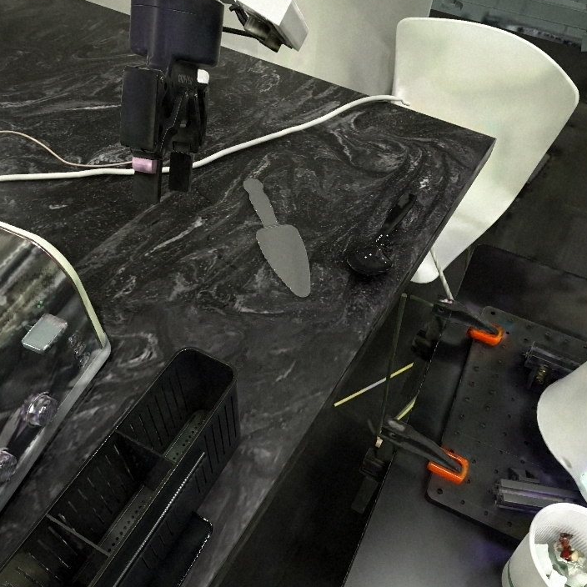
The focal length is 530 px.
- camera proximity the black spoon near (368, 264) vs point (58, 475): Point (58, 475)
- range to the thick white cable near (386, 97): 0.955 m
- shallower of point (574, 17) and point (54, 347): Point (54, 347)
- estimated depth of point (446, 459): 0.577 m
- point (107, 92) behind the cake server near (283, 240) (depth): 0.239 m
- point (446, 459)–the black spoon near (368, 264) distance: 0.255 m
- measured depth of point (295, 215): 0.749 m
- point (499, 549) camera range: 0.551 m
